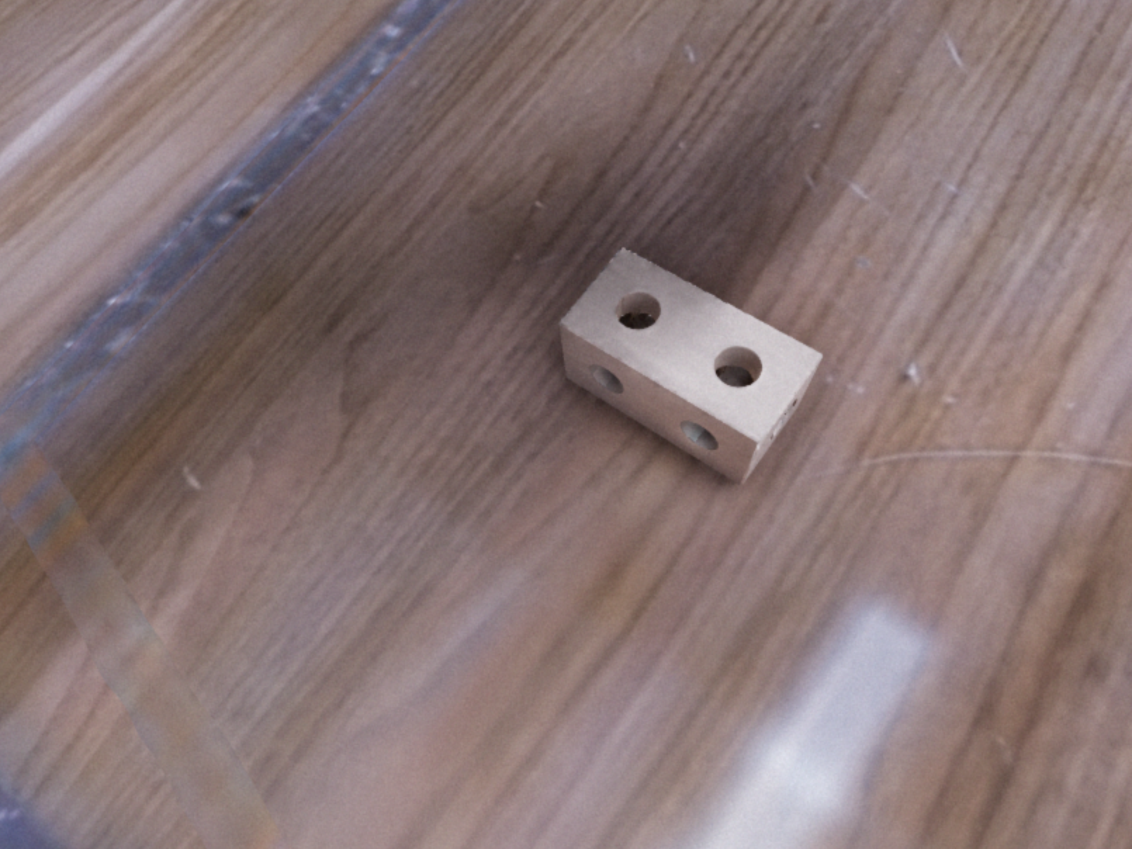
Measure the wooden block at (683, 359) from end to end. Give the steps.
Real size ≈ 6.2 cm
Endpoints: (580, 295), (786, 423)
Size in pixels = √((786 − 580)² + (423 − 295)²) = 243 px
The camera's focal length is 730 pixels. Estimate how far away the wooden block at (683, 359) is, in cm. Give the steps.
Distance = focal length × real size ÷ size in pixels = 730 × 6.2 ÷ 243 = 18.6 cm
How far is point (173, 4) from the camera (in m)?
0.306
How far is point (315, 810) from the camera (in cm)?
18.4
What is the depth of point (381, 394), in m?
0.226
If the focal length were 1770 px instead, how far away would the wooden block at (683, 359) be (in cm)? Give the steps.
Distance = focal length × real size ÷ size in pixels = 1770 × 6.2 ÷ 243 = 45.2 cm
